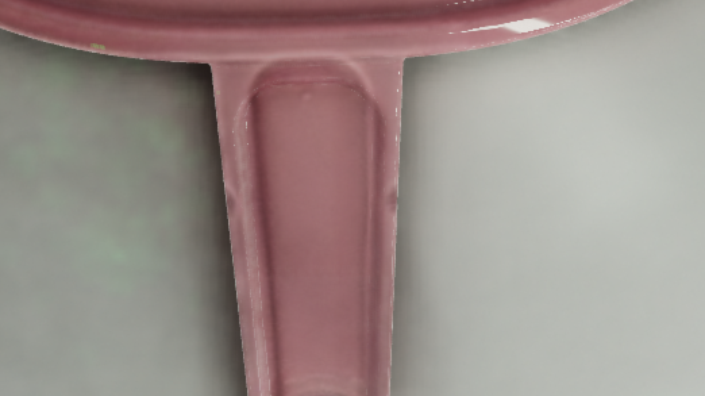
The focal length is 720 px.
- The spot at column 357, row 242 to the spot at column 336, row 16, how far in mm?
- 30 millimeters
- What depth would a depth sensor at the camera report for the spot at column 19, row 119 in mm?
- 93 millimeters
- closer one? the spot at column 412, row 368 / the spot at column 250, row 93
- the spot at column 250, row 93
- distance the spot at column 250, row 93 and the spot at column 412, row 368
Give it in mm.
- 55 millimeters
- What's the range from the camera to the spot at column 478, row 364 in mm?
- 116 millimeters
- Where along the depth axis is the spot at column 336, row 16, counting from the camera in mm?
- 82 millimeters
